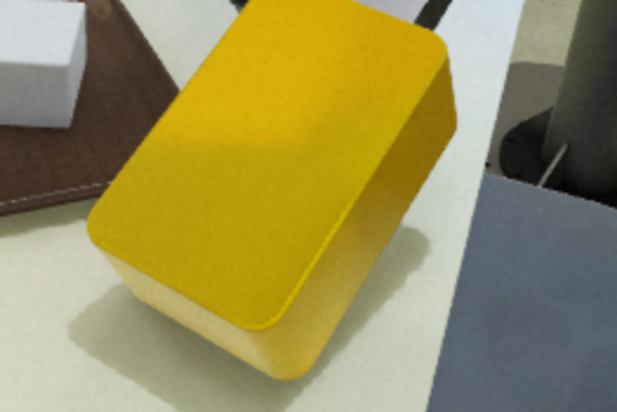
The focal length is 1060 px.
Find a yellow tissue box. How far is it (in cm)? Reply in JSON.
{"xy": [224, 184], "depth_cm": 60.6}
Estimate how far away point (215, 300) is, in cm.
56.7
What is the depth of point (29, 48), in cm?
79.3
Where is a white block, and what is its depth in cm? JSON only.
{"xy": [41, 64], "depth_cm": 77.9}
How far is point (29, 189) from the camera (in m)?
0.744
